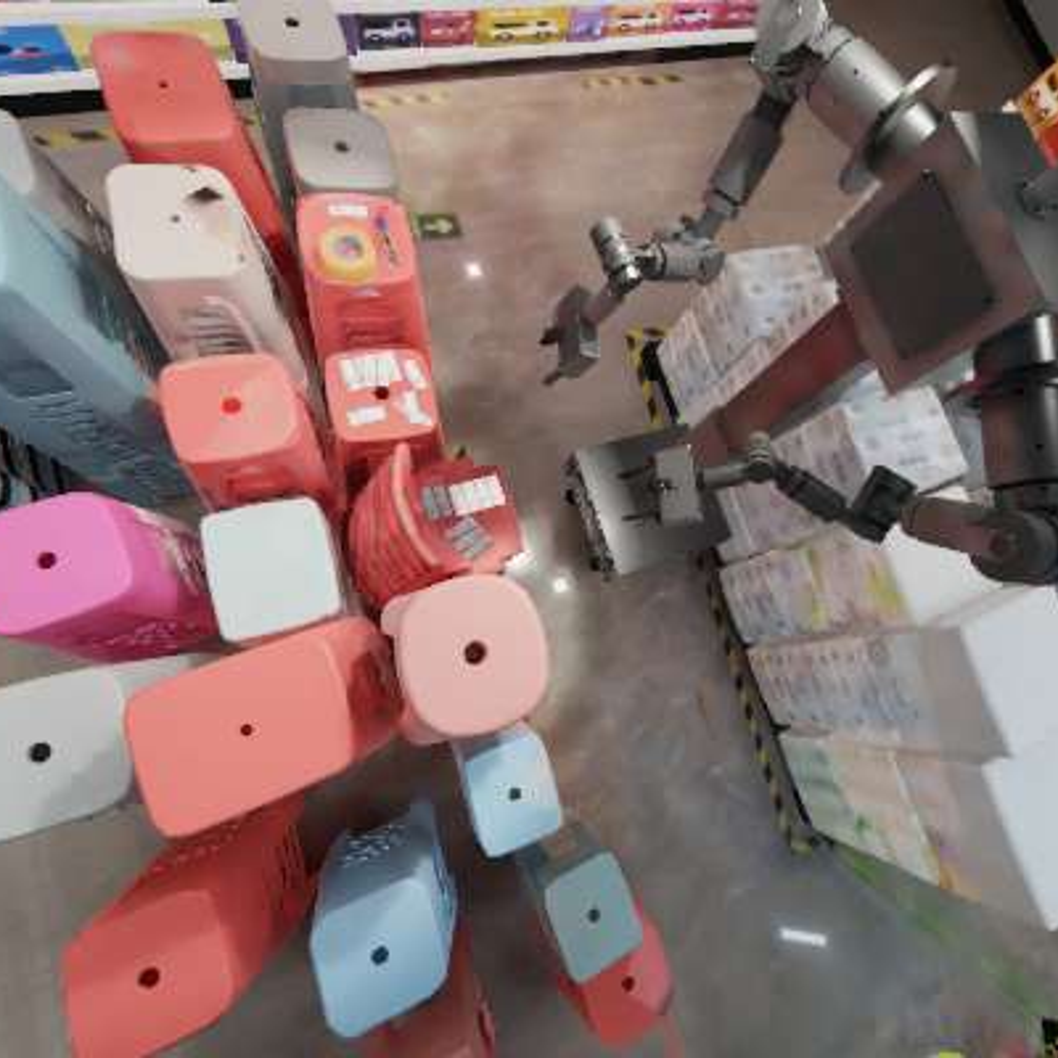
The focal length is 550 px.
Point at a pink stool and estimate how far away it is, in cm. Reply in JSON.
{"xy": [437, 633], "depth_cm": 91.0}
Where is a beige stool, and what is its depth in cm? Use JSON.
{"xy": [173, 249], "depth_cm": 124.5}
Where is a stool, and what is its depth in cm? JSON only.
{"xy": [226, 445], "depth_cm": 134.6}
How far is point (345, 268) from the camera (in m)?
1.41
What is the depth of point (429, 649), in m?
0.90
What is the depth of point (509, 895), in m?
2.06
